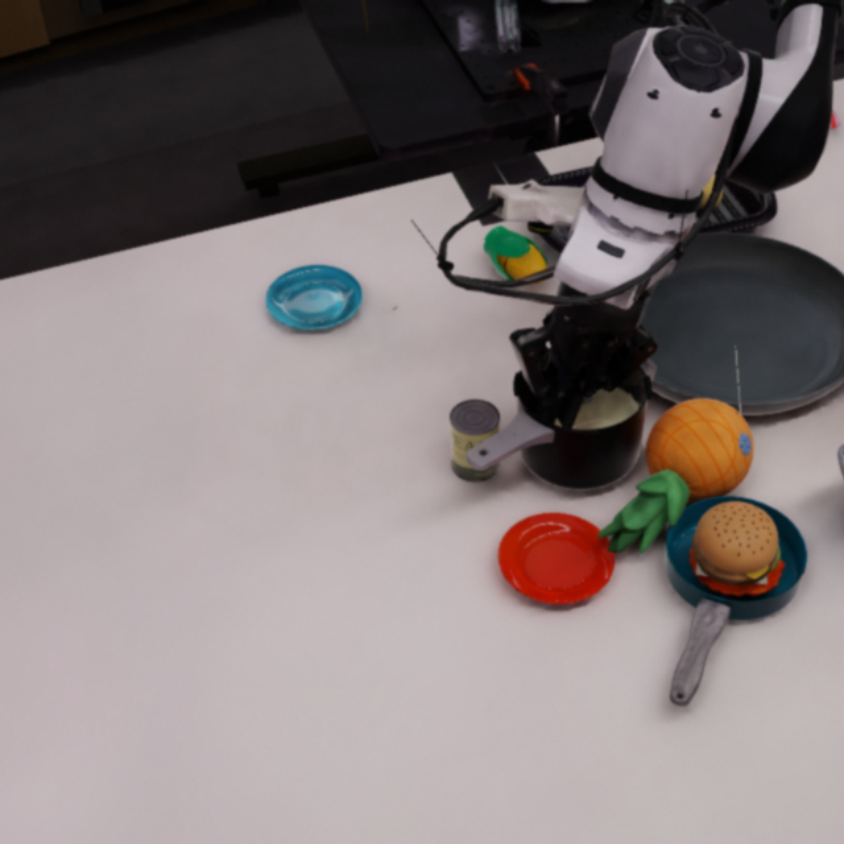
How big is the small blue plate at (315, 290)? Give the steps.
True size ≈ 10.0 cm
Opposite edges: (265, 297), (362, 297)
Apparent size = 362 - 265 = 97 px
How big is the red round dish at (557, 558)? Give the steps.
True size ≈ 9.7 cm
Opposite edges: (498, 558), (614, 558)
Apparent size = 614 - 498 = 116 px
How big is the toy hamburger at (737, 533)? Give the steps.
True size ≈ 7.6 cm
Opposite edges: (737, 501), (737, 595)
Apparent size = 595 - 501 = 94 px
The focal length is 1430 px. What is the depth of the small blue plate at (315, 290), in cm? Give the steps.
Distance = focal length × true size / apparent size = 1430 × 10.0 / 97 = 147.4 cm
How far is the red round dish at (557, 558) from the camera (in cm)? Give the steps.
Distance = focal length × true size / apparent size = 1430 × 9.7 / 116 = 119.6 cm
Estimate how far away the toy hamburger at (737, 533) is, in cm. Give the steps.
Distance = focal length × true size / apparent size = 1430 × 7.6 / 94 = 115.6 cm
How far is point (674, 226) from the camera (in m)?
1.08
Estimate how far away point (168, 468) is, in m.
1.31
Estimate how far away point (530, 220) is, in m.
1.17
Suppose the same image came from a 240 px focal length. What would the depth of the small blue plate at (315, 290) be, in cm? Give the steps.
Distance = focal length × true size / apparent size = 240 × 10.0 / 97 = 24.7 cm
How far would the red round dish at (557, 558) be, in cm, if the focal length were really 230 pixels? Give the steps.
Distance = focal length × true size / apparent size = 230 × 9.7 / 116 = 19.2 cm
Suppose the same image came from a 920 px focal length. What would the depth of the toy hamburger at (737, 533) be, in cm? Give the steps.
Distance = focal length × true size / apparent size = 920 × 7.6 / 94 = 74.4 cm
